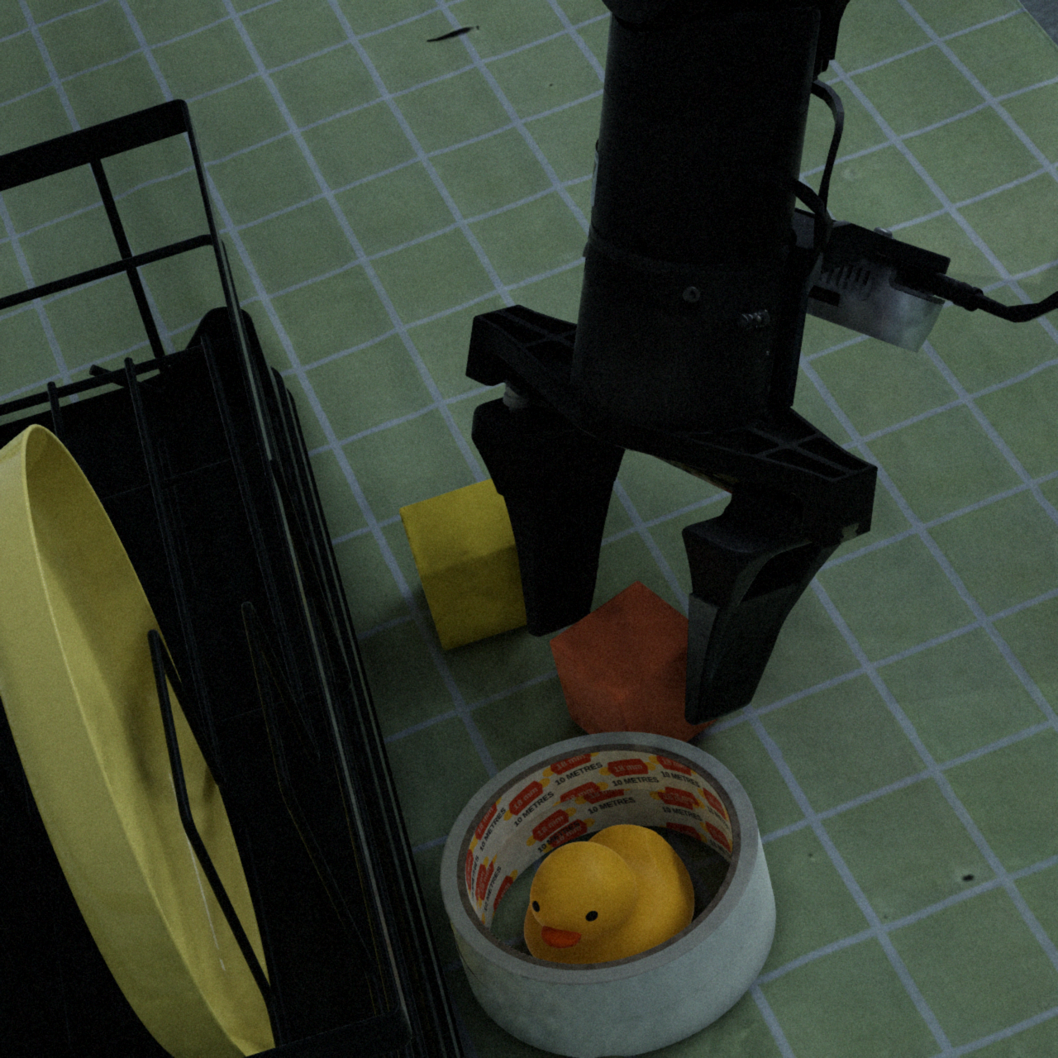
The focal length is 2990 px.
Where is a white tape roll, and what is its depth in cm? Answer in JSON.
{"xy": [477, 841], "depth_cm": 85.4}
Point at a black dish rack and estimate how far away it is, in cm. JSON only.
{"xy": [364, 1038], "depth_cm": 69.1}
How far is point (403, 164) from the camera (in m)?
1.152
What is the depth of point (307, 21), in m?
1.238
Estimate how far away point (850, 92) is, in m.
1.127
